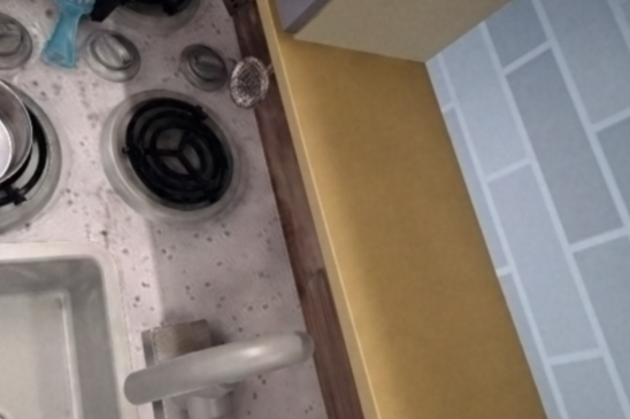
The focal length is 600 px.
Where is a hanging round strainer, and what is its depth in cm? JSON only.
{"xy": [256, 69], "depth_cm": 53.3}
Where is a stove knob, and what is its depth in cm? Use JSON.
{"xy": [197, 61], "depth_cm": 59.0}
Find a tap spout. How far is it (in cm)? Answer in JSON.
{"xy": [183, 374], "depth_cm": 30.4}
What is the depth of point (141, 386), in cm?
32.3
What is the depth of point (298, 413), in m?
0.529
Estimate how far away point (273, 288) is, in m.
0.563
